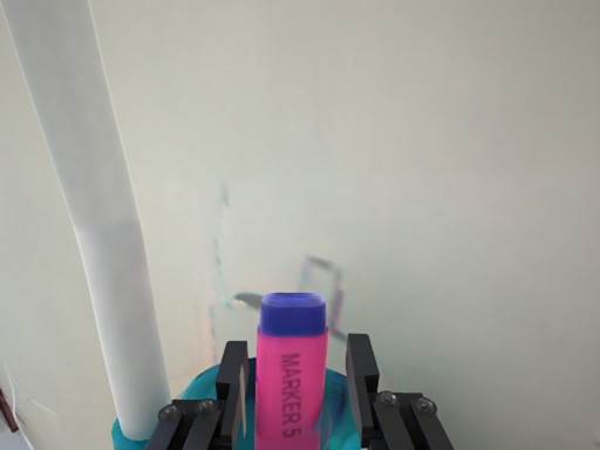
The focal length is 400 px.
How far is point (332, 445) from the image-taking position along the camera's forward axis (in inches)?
5.43

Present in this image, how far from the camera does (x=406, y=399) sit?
121 mm

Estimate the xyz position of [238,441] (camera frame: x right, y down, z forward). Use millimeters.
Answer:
(-27, 96, 180)

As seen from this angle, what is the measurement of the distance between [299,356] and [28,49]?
0.12 meters

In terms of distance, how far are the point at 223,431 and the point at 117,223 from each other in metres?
0.06

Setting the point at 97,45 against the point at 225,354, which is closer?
the point at 97,45

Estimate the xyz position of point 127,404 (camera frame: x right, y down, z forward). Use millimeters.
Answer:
(-54, 56, 127)

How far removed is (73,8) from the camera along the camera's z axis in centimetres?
8.5

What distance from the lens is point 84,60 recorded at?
0.295 feet

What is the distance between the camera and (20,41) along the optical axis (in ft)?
0.28

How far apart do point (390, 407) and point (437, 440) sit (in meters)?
0.01

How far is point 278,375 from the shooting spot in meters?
0.14

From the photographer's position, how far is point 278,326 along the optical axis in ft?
0.46

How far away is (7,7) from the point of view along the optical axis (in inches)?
3.22

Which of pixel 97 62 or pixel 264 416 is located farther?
pixel 264 416

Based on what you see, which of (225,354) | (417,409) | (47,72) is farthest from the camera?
(225,354)

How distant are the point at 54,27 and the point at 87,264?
5.9cm

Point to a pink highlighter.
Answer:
[302, 383]
